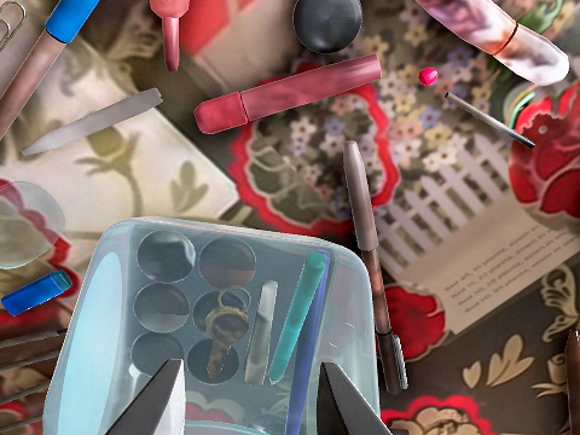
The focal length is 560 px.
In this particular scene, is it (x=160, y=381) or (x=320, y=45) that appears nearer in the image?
(x=160, y=381)

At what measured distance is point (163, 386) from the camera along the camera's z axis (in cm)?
9.4

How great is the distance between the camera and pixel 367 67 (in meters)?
0.219

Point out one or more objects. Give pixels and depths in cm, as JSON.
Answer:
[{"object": "small blue stick", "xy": [17, 299], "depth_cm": 25.8}, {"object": "clear lens", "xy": [13, 232], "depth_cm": 24.6}, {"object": "pink marker", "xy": [312, 86], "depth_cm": 22.0}, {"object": "thin rod", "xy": [39, 387], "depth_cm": 28.5}]

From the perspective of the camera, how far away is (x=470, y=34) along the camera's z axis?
0.214 m

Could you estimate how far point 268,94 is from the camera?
220mm

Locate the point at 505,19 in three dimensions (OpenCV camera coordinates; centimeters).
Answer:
(8.0, -7.4, 21.3)

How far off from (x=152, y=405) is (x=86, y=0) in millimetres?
167

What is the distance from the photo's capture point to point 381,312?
0.878 ft

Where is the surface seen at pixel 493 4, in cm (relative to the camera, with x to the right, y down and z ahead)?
(7.5, -7.9, 21.2)

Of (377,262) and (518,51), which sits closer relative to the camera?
(518,51)

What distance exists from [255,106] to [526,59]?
0.105 m

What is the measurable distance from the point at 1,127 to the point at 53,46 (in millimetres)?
42

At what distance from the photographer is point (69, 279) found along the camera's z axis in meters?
0.260

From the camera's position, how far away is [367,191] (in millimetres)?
242

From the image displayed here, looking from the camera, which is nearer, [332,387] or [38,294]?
[332,387]

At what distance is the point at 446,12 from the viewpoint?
0.691 feet
